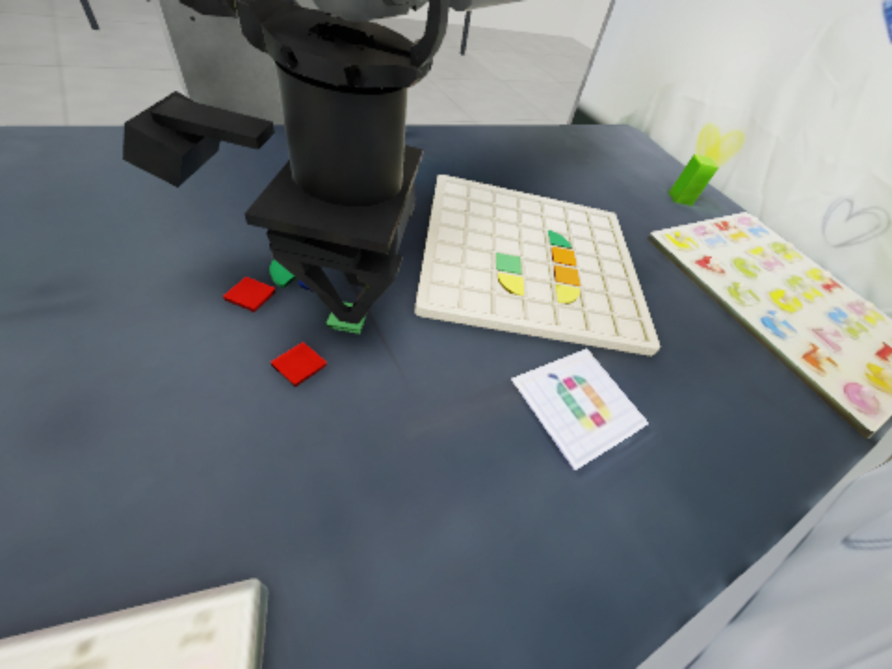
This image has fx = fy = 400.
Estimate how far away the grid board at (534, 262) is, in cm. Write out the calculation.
True size ≈ 21.9 cm
Edge pixels: (425, 244), (639, 281)
Size in pixels = sqrt((639 - 425)^2 + (281 - 244)^2) = 217 px
Depth = focal length * true size / size in pixels = 400 * 21.9 / 217 = 40.4 cm
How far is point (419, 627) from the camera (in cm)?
19.7
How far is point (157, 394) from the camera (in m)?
0.239
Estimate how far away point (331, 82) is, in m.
0.158
